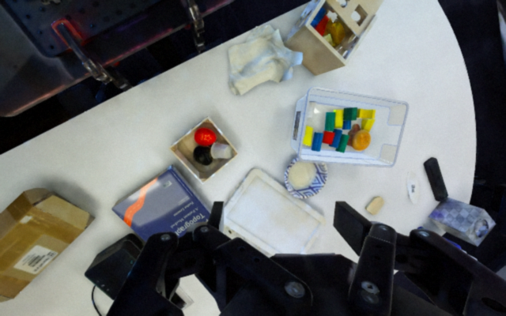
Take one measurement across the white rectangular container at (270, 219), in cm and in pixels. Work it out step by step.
Actual size ≈ 19.5 cm
Edge pixels: (254, 243), (290, 193)
Apparent size = √((290 − 254)² + (243 − 193)²) = 62 px
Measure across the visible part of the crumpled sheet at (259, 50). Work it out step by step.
Actual size ≈ 14.1 cm
Edge pixels: (253, 30), (268, 79)
Apparent size = √((268 − 253)² + (79 − 30)²) = 51 px
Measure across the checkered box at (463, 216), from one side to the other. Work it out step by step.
Actual size ≈ 14.6 cm
Edge pixels: (454, 236), (469, 204)
Apparent size = √((469 − 454)² + (236 − 204)²) = 35 px
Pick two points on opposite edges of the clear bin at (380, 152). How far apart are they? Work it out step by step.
Actual size ≈ 33.2 cm
Edge pixels: (294, 121), (401, 139)
Apparent size = √((401 − 294)² + (139 − 121)²) = 109 px
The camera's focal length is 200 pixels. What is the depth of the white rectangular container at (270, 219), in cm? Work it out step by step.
Distance = focal length × actual size / apparent size = 200 × 19.5 / 62 = 62.9 cm
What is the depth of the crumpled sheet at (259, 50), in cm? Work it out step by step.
Distance = focal length × actual size / apparent size = 200 × 14.1 / 51 = 55.3 cm
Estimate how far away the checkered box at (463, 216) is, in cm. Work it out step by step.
Distance = focal length × actual size / apparent size = 200 × 14.6 / 35 = 83.4 cm
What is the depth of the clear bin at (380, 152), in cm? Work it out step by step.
Distance = focal length × actual size / apparent size = 200 × 33.2 / 109 = 60.9 cm
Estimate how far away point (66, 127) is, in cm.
50.9
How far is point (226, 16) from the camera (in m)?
1.211
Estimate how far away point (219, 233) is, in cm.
10.4
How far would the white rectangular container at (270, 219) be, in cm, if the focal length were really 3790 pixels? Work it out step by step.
Distance = focal length × actual size / apparent size = 3790 × 19.5 / 62 = 1192.0 cm
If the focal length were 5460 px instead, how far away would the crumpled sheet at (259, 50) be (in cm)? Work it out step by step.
Distance = focal length × actual size / apparent size = 5460 × 14.1 / 51 = 1509.5 cm
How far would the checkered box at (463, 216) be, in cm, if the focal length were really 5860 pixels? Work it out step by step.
Distance = focal length × actual size / apparent size = 5860 × 14.6 / 35 = 2444.5 cm
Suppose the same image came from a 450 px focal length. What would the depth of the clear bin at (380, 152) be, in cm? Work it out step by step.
Distance = focal length × actual size / apparent size = 450 × 33.2 / 109 = 137.1 cm
